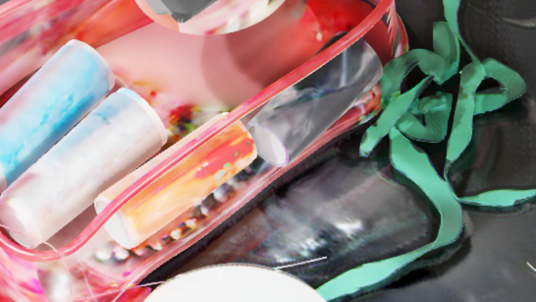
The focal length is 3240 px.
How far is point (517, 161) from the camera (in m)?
1.01
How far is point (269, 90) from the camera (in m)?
0.99
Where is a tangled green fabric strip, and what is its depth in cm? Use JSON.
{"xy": [417, 165], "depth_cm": 101.2}
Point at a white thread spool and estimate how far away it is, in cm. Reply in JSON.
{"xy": [78, 162], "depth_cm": 99.5}
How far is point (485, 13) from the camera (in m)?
1.05
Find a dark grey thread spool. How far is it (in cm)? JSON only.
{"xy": [299, 124], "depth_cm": 100.3}
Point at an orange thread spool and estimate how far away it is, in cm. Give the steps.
Position in the image: (228, 151)
Endpoints: (123, 229), (252, 136)
Apparent span = √((252 − 123)² + (229 − 136)²) = 159 px
Real span ≈ 5.1 cm
Distance = focal length × real span / apparent span = 3240 × 5.1 / 159 = 103.9 cm
